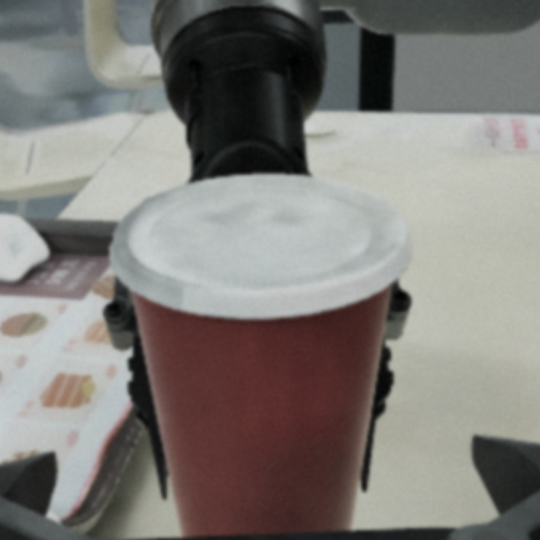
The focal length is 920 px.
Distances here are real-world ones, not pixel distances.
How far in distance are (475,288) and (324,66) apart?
1.397 feet

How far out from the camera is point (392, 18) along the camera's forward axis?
0.521m

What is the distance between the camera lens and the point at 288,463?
27.5 cm

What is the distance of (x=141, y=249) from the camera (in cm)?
27.2

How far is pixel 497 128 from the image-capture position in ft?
3.867

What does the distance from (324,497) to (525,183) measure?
2.598 feet

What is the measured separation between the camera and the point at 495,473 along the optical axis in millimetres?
202

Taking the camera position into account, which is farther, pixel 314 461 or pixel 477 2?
pixel 477 2

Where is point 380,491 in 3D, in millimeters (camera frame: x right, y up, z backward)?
(69, -139, -570)

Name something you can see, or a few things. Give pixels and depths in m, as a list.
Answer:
- red white paper (531, 128): 1.176 m
- chair (12, 175): 2.036 m

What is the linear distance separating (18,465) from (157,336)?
8.6cm

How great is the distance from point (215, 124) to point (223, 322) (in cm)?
15.2

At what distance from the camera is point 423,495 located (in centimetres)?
56.7

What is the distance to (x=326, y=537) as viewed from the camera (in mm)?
137

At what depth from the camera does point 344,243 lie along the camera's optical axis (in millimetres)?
271

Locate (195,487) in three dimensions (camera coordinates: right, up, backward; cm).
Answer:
(-2.4, -7.0, -29.0)
